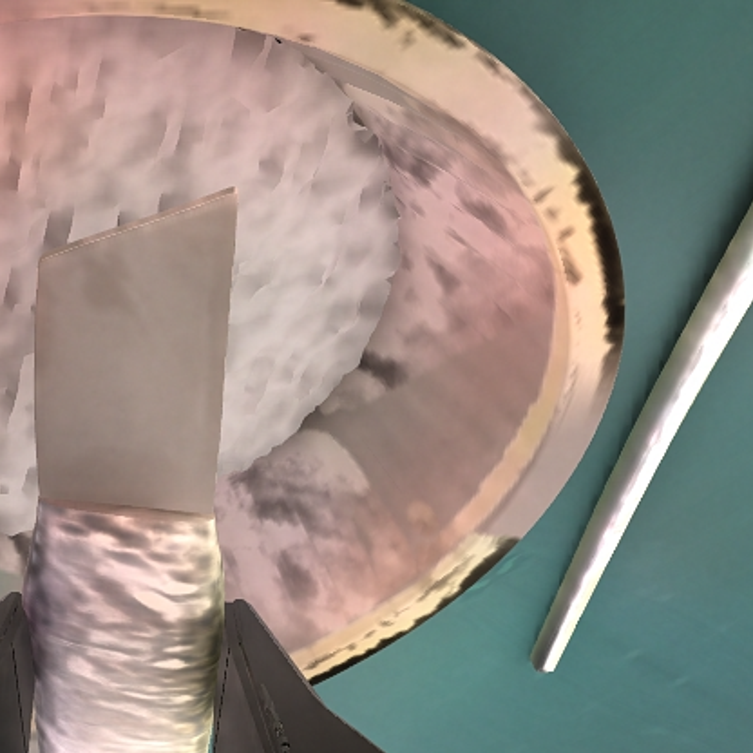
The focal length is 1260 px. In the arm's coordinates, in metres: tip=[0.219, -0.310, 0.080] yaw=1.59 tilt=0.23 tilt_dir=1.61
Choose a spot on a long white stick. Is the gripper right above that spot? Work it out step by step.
Long white stick: pixel (645, 440)
Where the gripper would land: (64, 292)
Error right in the picture ~ 0.108 m
Error up in the picture ~ -0.055 m
Picture right, in the arm's axes = (cos(yaw), sin(yaw)) = (cos(1.59), sin(1.59)) = (-0.019, 1.000)
Picture up, in the arm's axes = (-sin(yaw), cos(yaw)) = (-1.000, -0.019)
Move = error right * picture right + error up * picture up = 0.108 * (-0.019, 1.000) + (-0.055) * (-1.000, -0.019) = (0.053, 0.109) m
New position = tip + move = (0.219, -0.310) + (0.053, 0.109) = (0.272, -0.201) m
Distance to move = sqrt(0.053**2 + 0.109**2) = 0.121 m
Lined up (within 0.02 m)? 0.121 >= 0.02, so no
